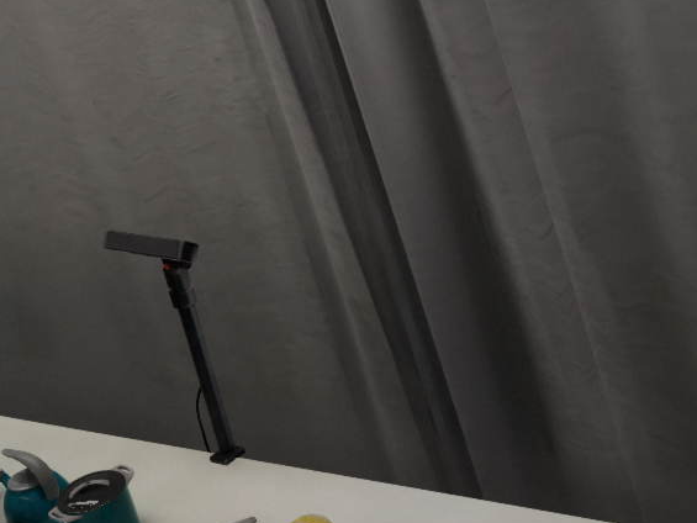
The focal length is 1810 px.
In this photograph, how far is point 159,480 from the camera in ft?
9.66

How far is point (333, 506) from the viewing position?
2.73 m

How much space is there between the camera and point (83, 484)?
110.22 inches

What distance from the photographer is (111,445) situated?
309.5cm

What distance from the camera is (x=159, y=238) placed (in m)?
2.76

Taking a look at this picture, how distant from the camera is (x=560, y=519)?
2.53 metres

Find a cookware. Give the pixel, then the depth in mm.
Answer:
(69,498), 2794 mm

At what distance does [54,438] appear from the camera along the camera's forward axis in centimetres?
317.8

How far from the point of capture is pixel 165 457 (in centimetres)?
300.8

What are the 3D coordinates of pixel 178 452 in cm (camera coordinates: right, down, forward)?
(-28.4, 31.8, 301.1)
